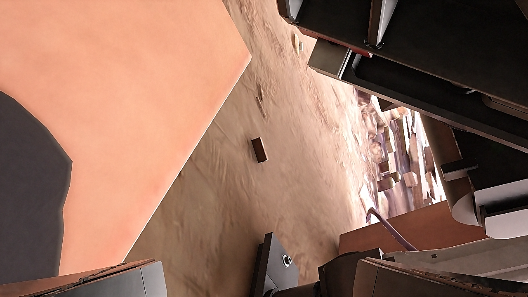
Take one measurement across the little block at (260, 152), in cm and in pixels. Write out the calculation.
Real span ≈ 3.4 cm
Opposite edges: (256, 138), (263, 161)
Span in pixels = √((263 − 256)² + (161 − 138)²) = 24 px
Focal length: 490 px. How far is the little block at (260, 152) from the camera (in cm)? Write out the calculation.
Distance = focal length × real span ÷ span in pixels = 490 × 3.4 ÷ 24 = 69.4 cm
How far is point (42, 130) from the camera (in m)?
0.153
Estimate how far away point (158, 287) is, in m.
0.106
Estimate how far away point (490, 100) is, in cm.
11.3
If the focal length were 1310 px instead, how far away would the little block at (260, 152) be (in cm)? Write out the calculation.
Distance = focal length × real span ÷ span in pixels = 1310 × 3.4 ÷ 24 = 185.6 cm
